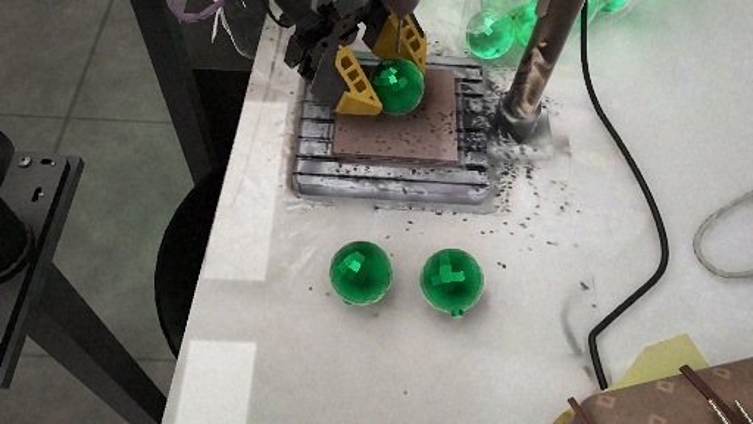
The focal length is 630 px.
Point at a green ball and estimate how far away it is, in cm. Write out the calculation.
Location: (352, 265)
Opposite edges: (329, 273), (392, 273)
Span in pixels = 392 - 329 = 63 px
Real span ~ 4.9 cm
Distance from the camera = focal length * real span / span in pixels = 630 * 4.9 / 63 = 49.0 cm
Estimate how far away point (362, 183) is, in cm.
55.5
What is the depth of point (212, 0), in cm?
114.3
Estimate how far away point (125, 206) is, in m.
1.414
